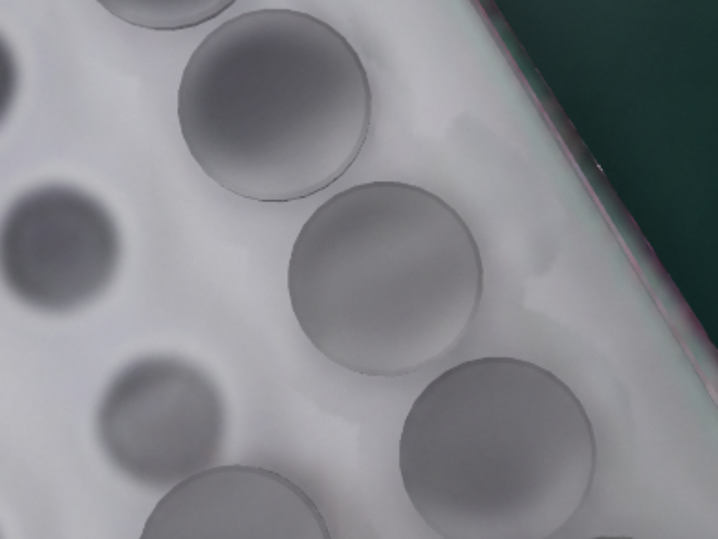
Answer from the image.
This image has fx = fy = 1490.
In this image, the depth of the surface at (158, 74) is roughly 15.6 cm.
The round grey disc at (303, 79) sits 15.3 cm from the camera.
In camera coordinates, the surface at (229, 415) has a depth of 15.2 cm.
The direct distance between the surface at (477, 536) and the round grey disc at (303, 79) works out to 5.0 cm.
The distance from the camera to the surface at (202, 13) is 15.4 cm.
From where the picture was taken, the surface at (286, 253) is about 15.4 cm away.
